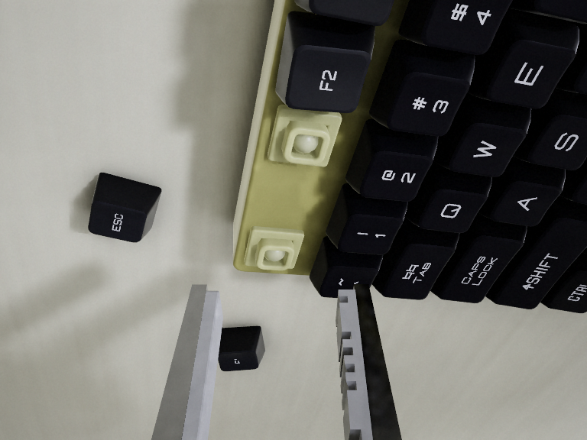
**Question:** What's the length of the vector from the surface at (95, 126) to the surface at (162, 334) (centimeters)?
**Answer:** 9.7 centimetres

**Question:** Okay, the surface at (545, 312) versus the black esc keycap at (114, 195): which one's closer to the camera?
**Answer:** the black esc keycap at (114, 195)

**Question:** Tell me the distance between the camera and the surface at (204, 239). Report lengths in centimeters.
**Answer:** 16.7 centimetres

**Question:** between the surface at (139, 221) and the surface at (162, 334) which is further from camera
**Answer:** the surface at (162, 334)

**Question:** What's the range from the camera to the surface at (526, 334) (centimeters)?
**Answer:** 20.9 centimetres

**Question:** The surface at (95, 126) is how far from the camera (centimeters)?
**Answer:** 13.7 centimetres

